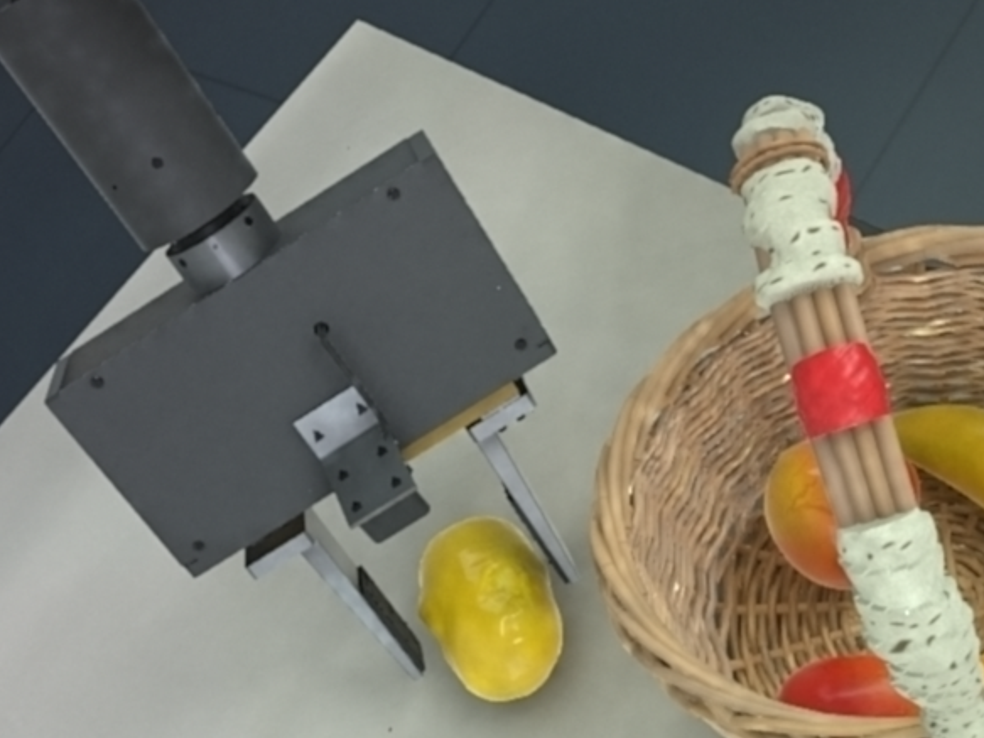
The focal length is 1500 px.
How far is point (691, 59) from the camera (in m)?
1.788
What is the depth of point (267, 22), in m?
2.059
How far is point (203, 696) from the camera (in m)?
0.660
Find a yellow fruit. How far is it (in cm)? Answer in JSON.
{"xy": [466, 578], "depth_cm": 58.5}
